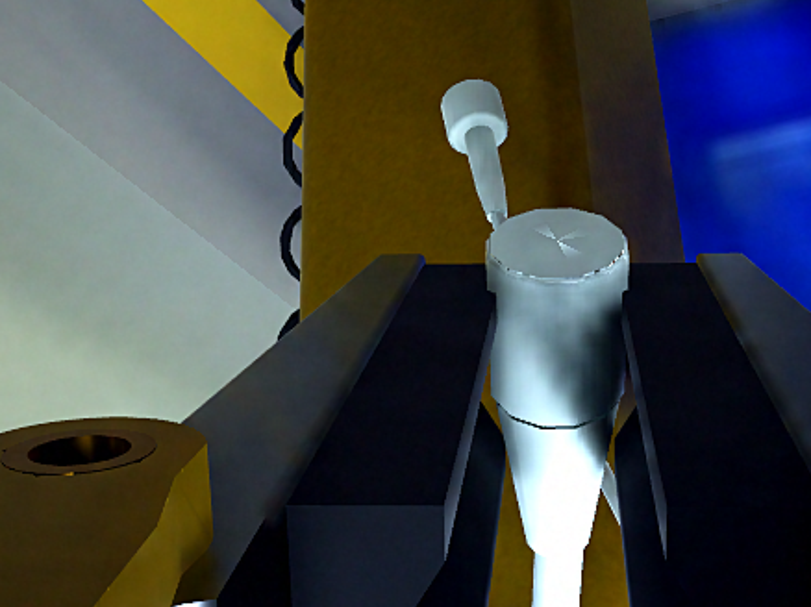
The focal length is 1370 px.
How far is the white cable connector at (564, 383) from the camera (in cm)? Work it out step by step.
Physical size ≈ 1.2 cm
Opposite edges: (491, 383), (623, 383)
Size in pixels = 623 − 491 = 132 px
Distance from the camera = focal length × physical size ÷ size in pixels = 1370 × 1.2 ÷ 132 = 12.5 cm
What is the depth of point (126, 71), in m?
1.217
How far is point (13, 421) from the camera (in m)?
1.750
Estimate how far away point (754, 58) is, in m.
1.148
